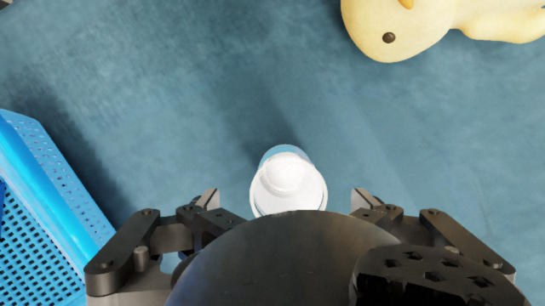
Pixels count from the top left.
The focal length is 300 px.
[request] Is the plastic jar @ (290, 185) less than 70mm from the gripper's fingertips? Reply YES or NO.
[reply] YES
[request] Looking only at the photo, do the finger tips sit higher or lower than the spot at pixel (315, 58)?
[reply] In the photo, the finger tips appear lower than the spot at pixel (315, 58).
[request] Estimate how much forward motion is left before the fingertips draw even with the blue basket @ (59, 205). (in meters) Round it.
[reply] Something like 0.02m.
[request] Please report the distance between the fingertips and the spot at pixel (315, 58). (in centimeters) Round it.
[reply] My estimate: 16cm.
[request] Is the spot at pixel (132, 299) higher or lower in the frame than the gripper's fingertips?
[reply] In the frame, the spot at pixel (132, 299) appears lower than the gripper's fingertips.
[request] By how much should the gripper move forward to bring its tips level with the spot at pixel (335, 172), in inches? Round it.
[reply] 5in along the approach axis.
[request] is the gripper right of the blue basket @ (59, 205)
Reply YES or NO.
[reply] YES
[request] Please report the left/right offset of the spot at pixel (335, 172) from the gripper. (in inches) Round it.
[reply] 2in right, roughly.
